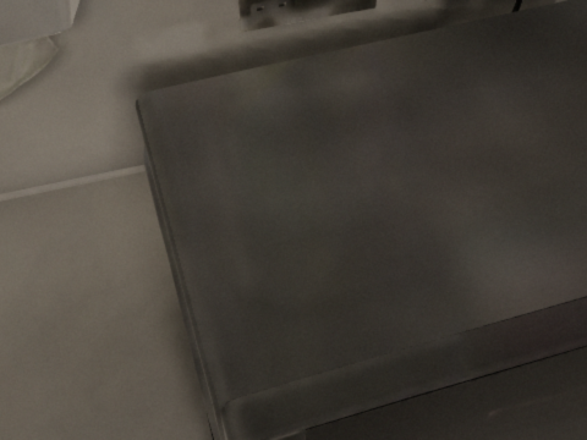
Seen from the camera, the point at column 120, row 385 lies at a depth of 65cm.
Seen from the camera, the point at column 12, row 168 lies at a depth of 77cm.
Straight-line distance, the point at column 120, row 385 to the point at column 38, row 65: 30cm.
